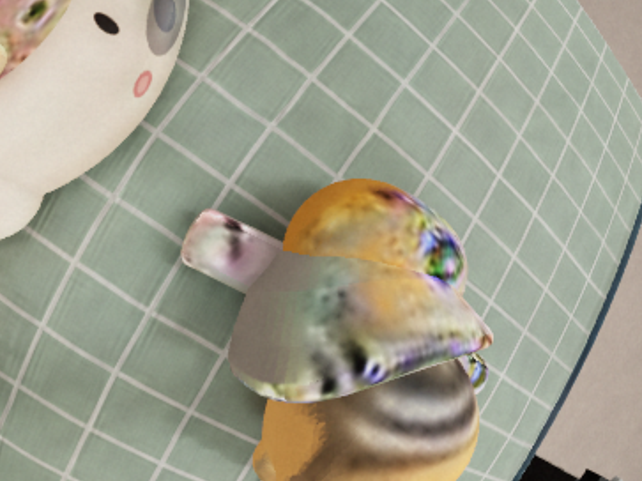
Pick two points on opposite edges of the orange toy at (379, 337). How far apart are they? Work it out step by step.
True size ~ 9.4 cm
Endpoints: (244, 384), (470, 307)
Size in pixels = sqrt((470 - 244)**2 + (384 - 307)**2) = 239 px
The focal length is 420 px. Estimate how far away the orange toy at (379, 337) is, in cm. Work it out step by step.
Distance from the camera = focal length * true size / size in pixels = 420 * 9.4 / 239 = 16.5 cm
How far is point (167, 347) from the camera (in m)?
0.204
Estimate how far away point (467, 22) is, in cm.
26.0
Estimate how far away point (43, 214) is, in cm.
16.8
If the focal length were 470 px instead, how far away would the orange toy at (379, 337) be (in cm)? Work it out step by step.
Distance from the camera = focal length * true size / size in pixels = 470 * 9.4 / 239 = 18.5 cm
